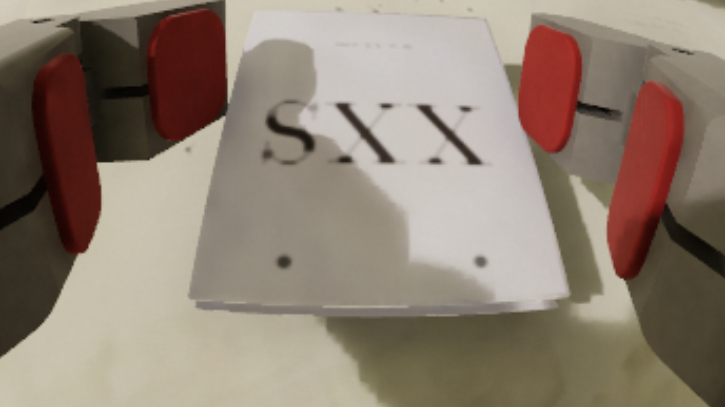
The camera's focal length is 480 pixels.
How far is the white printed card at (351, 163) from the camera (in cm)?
13.3
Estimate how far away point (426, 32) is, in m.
0.170
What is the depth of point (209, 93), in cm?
12.4
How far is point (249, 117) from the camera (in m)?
0.138
